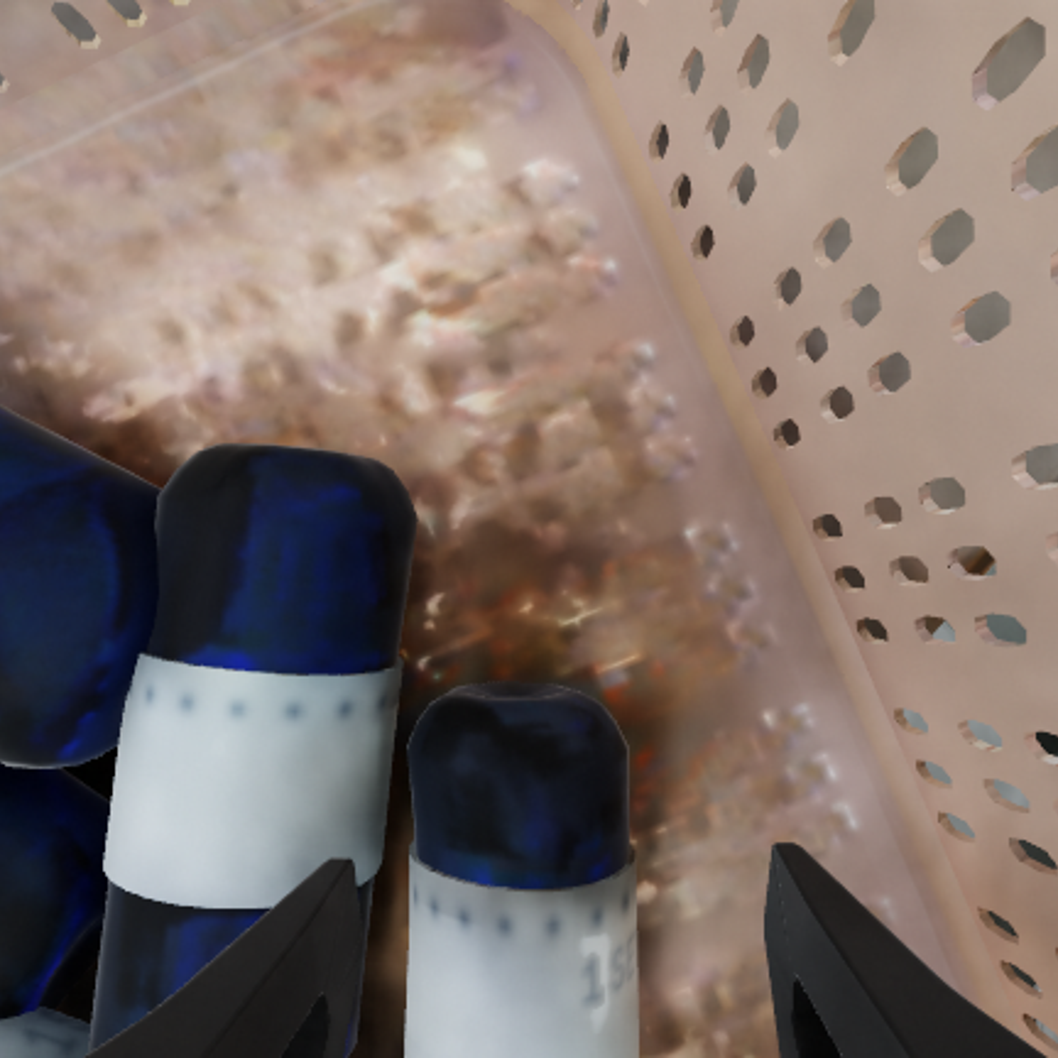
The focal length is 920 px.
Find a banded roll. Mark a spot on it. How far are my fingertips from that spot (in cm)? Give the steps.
Where the fingertips would meet: pixel (561, 890), depth ≈ 11.2 cm
Banded roll: pixel (481, 875), depth ≈ 12.8 cm
Ahead = object depth - fingertip depth = 12.8 - 11.2 = 1.6 cm
Right of the fingertips ≈ -1.1 cm
Down from the fingertips ≈ 0.4 cm
Straight-line distance = √(ahead² + right² + down²) = √(1.6² + (-1.1)² + 0.4²) = 2.0 cm
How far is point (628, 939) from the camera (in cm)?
13.4
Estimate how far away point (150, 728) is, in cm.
12.8
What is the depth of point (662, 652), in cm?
16.4
